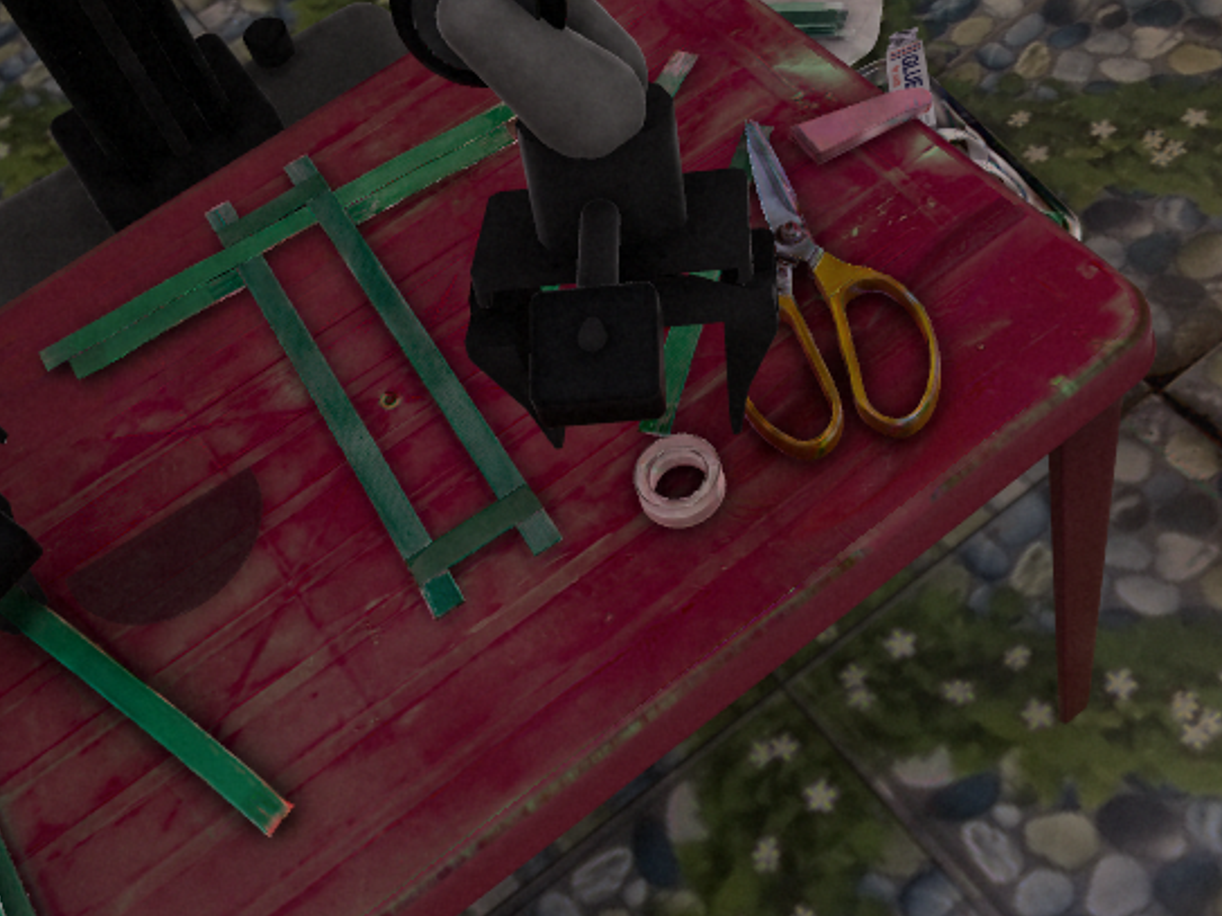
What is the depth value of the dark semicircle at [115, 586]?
68 cm.
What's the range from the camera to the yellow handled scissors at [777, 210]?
73 cm.
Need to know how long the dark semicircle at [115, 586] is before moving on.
9 cm.
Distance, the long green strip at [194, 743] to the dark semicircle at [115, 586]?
10 cm.
